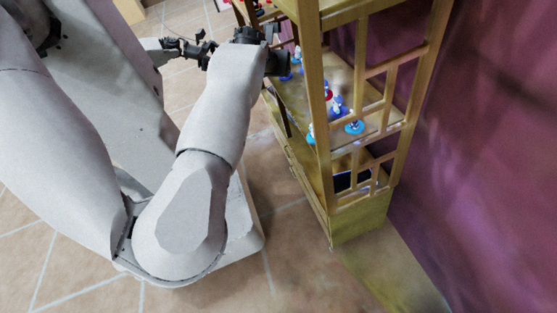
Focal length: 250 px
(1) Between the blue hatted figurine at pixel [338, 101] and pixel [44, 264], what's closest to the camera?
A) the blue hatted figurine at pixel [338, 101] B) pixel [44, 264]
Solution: A
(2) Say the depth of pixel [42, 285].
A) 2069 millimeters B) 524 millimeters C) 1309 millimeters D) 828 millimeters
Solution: C
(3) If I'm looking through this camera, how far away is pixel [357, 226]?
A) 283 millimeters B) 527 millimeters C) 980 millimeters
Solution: C
